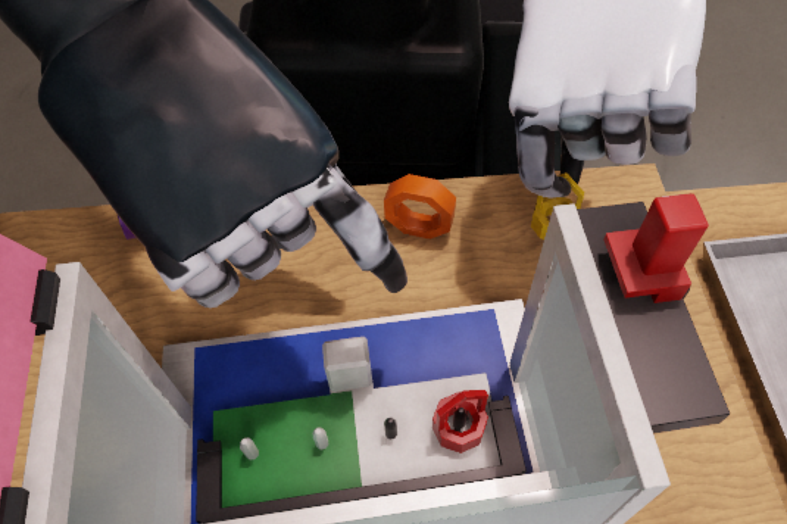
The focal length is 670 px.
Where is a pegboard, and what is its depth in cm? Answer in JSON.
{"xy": [336, 445], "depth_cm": 33.0}
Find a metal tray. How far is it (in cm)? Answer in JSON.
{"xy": [742, 280], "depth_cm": 44.1}
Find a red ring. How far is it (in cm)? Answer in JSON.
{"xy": [472, 396], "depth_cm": 30.2}
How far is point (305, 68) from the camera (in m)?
0.651
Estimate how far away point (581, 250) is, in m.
0.237
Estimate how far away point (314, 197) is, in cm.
24.2
